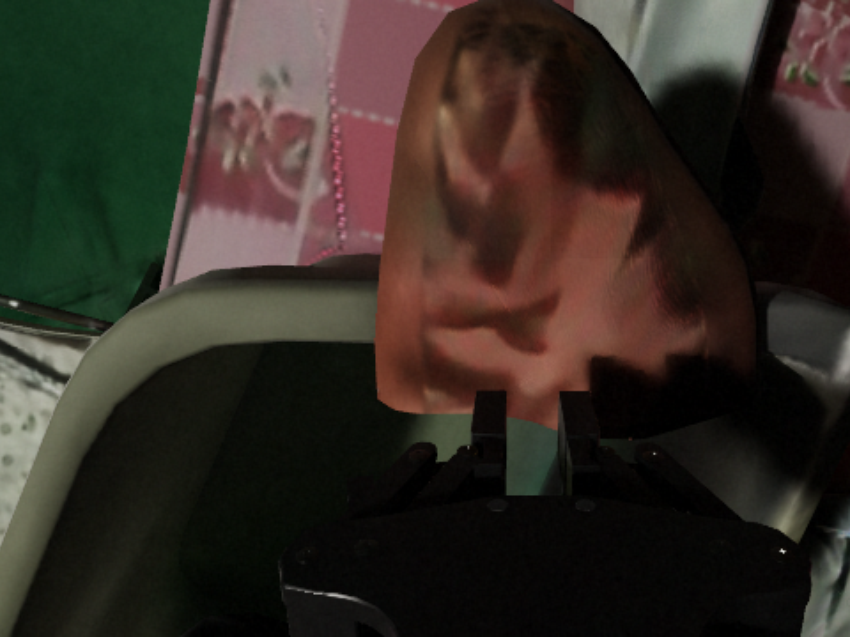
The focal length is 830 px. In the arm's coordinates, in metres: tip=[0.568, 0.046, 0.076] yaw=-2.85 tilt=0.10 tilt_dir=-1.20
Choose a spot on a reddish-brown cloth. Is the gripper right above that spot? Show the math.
Reddish-brown cloth: at (503, 107)
Where the gripper would land: (529, 344)
Offset right in the picture: about -0.008 m
Offset up in the picture: about 0.072 m
Picture right, in the arm's axes = (cos(yaw), sin(yaw)) = (cos(-2.85), sin(-2.85)) = (-0.958, -0.287)
Picture up, in the arm's axes = (-sin(yaw), cos(yaw)) = (0.287, -0.958)
Move = offset right * picture right + offset up * picture up = -0.008 * (-0.958, -0.287) + 0.072 * (0.287, -0.958) = (0.028, -0.067) m
Goal = tip + move = (0.568, 0.046) + (0.028, -0.067) = (0.596, -0.021) m
Length of the move = sqrt(0.028^2 + (-0.067)^2) = 0.073 m
Lined up (within 0.02 m)? 0.073 >= 0.02, so no
